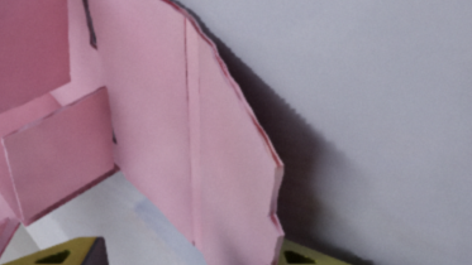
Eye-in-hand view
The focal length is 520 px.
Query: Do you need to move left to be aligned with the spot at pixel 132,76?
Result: Yes.
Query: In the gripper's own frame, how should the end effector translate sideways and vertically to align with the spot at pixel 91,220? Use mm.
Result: Move the gripper 69 millimetres to the left and 124 millimetres down.
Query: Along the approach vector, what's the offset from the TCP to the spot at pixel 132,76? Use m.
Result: 0.039 metres or so.
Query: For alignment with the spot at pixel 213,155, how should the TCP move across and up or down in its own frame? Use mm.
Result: The in-plane displacement from the gripper axis to the spot at pixel 213,155 amounts to 7 millimetres to the right and 19 millimetres up.
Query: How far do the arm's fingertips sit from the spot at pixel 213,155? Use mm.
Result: About 23 millimetres.
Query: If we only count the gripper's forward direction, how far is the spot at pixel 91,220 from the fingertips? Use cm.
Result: Around 14.2 centimetres forward.
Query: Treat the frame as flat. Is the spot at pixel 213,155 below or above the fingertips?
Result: In the frame, the spot at pixel 213,155 is above the fingertips.
